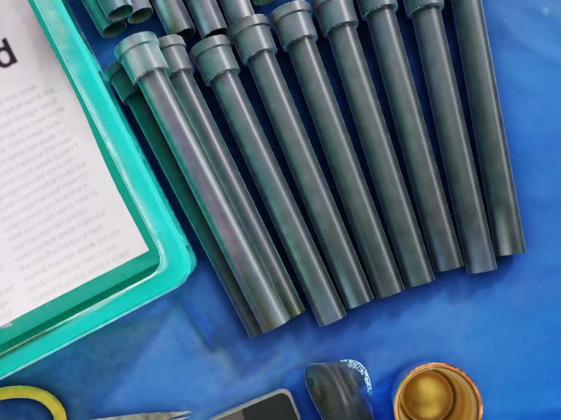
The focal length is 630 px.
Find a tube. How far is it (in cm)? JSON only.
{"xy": [259, 154], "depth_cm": 50.0}
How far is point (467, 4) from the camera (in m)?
0.506
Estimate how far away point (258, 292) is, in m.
0.471
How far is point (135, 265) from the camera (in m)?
0.457
